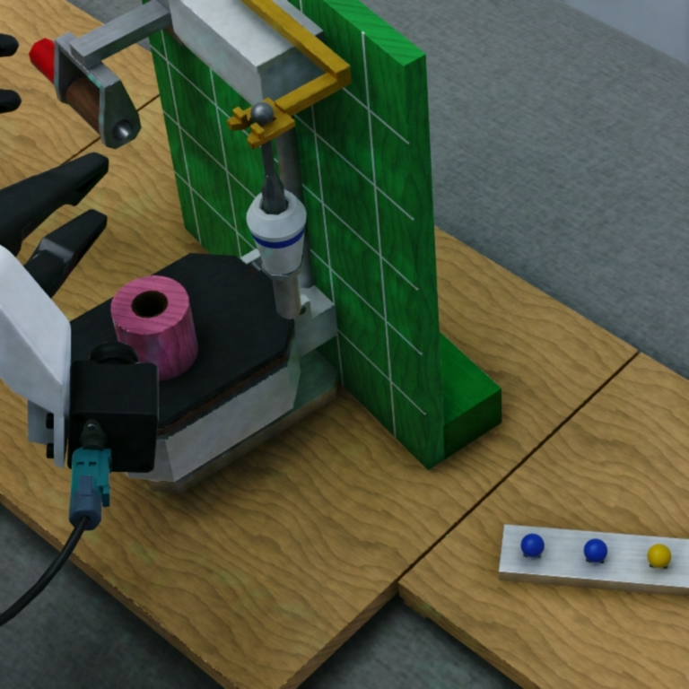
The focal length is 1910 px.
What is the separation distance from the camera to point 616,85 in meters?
1.04

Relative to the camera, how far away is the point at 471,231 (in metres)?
0.95

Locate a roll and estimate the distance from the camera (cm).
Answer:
(138,305), 78.1 cm

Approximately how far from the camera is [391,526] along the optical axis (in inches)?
32.15

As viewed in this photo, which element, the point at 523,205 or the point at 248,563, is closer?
the point at 248,563

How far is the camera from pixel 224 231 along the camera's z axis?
0.90 meters

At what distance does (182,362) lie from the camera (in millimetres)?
786

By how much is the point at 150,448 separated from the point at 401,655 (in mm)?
202

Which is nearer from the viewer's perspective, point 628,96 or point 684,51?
point 628,96

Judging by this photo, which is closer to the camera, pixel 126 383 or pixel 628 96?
pixel 126 383

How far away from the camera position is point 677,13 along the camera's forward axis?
1.23 metres

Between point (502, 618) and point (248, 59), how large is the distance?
254 mm

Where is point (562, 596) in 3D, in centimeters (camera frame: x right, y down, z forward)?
(9.0, 10.4, 78.7)

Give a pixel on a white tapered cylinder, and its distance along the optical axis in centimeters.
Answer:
(286,232), 68.7 centimeters

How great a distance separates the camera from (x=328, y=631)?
0.78 metres

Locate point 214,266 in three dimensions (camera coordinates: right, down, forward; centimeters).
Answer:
(-5.6, -3.4, 82.9)

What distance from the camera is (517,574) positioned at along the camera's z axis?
789 millimetres

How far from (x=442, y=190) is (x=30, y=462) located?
0.26 metres

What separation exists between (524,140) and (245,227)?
0.20m
